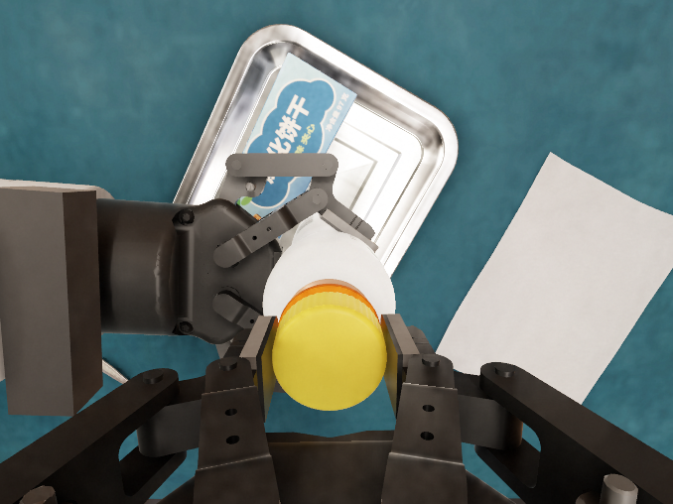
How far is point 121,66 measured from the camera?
0.33 meters

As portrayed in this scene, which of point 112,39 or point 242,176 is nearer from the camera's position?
point 242,176

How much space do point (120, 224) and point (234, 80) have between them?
0.546 feet

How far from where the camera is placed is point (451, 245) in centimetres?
36.8

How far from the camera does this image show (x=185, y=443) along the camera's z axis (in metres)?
0.11

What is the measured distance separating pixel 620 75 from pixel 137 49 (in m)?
0.39

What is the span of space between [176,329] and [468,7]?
1.053ft

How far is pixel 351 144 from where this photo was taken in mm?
346

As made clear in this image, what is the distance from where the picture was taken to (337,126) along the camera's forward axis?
0.980 ft

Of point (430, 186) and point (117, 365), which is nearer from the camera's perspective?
point (430, 186)

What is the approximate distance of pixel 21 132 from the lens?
0.34 metres

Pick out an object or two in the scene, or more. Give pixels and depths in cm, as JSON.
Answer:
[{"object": "blue cookie box", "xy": [311, 123], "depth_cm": 29.8}, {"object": "paper sheet", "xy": [568, 283], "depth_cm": 37.6}]

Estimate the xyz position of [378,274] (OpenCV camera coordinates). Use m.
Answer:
(0.019, 0.010, 0.183)

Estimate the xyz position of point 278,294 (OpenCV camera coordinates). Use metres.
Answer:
(-0.025, 0.018, 0.178)

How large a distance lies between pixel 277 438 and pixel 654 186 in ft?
1.35

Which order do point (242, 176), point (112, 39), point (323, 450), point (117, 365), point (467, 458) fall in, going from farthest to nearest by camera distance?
point (467, 458) → point (117, 365) → point (112, 39) → point (242, 176) → point (323, 450)

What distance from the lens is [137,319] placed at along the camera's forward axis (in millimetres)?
205

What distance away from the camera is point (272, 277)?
7.34 inches
